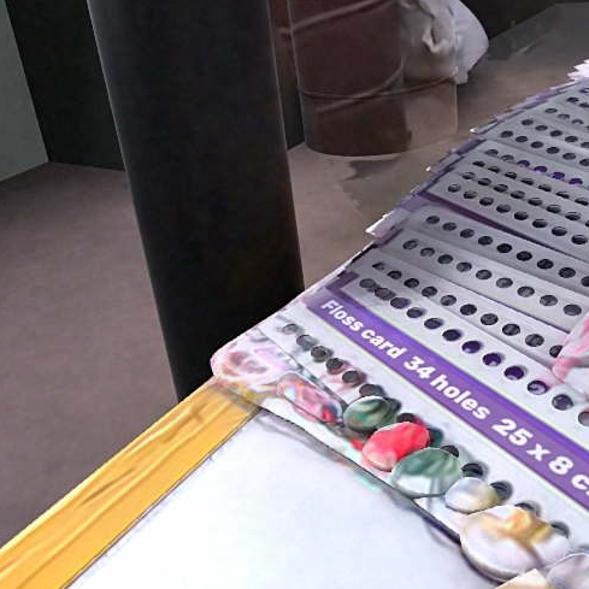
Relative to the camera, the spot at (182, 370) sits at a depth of 63.0 centimetres.
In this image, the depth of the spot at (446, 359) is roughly 37.7 centimetres.
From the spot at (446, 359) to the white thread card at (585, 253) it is 12.6 centimetres.
